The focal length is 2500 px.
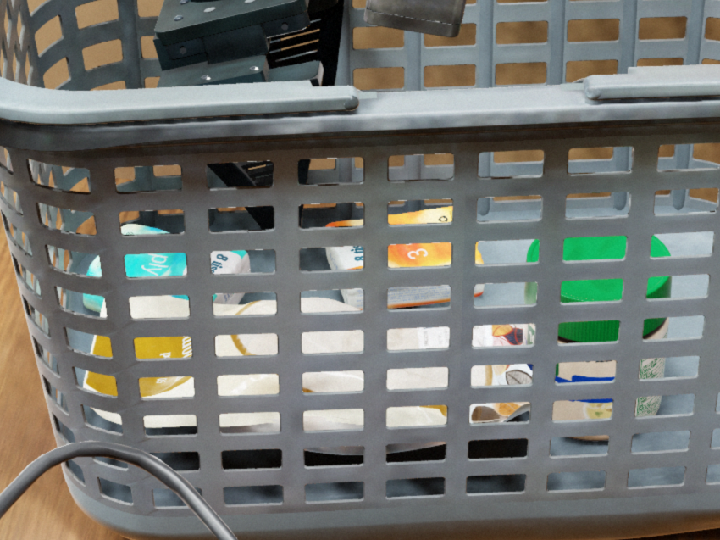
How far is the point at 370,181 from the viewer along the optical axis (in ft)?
3.266

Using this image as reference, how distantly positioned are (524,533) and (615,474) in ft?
0.181

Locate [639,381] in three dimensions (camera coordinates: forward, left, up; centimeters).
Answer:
(107.3, -12.0, -4.8)

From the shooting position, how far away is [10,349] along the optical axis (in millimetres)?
1282

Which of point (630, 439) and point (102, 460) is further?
point (102, 460)

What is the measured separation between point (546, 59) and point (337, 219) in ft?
0.455

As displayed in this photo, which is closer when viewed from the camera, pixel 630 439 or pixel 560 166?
pixel 560 166

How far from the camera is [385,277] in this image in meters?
1.027

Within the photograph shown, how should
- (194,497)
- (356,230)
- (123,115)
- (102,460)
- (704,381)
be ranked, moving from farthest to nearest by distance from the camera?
(102,460), (704,381), (356,230), (123,115), (194,497)

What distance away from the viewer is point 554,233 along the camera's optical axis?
40.04 inches

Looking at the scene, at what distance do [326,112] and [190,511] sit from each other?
0.236 metres

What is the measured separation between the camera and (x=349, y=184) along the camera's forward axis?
3.267ft

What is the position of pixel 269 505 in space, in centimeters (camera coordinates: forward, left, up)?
(111.0, 4.0, -10.5)

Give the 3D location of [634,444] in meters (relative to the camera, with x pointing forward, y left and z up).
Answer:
(1.175, -0.129, -0.082)

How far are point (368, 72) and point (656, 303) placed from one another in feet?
1.146

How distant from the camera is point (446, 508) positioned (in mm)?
1119

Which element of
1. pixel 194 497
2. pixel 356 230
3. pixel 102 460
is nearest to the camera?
pixel 194 497

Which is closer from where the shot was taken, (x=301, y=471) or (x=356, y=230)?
(x=356, y=230)

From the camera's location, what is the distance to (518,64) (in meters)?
1.332

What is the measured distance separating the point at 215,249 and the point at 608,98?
17.3 centimetres

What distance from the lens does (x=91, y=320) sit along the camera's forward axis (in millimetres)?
1038

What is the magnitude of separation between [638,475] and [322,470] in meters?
0.157

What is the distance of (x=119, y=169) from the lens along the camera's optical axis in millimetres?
1408
